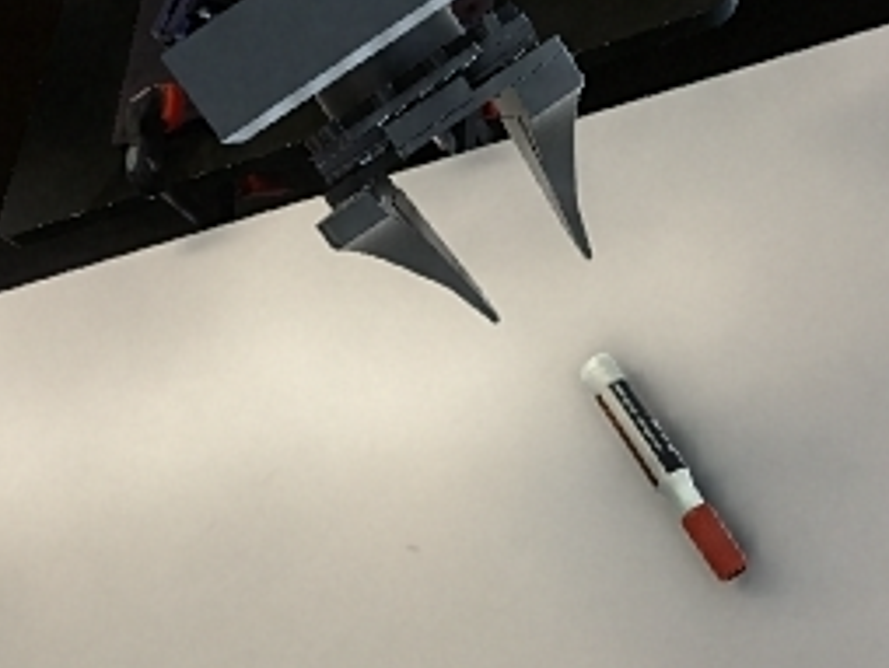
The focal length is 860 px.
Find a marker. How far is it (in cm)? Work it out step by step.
Location: (666, 466)
Opposite edges: (591, 359), (689, 506)
Apparent size = √((689 - 591)² + (506 - 359)²) = 177 px
True size ≈ 8.4 cm
Depth = focal length × true size / apparent size = 860 × 8.4 / 177 = 40.8 cm
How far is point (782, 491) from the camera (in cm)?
38.8
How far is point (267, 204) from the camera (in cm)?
181.4
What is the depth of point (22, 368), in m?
0.595
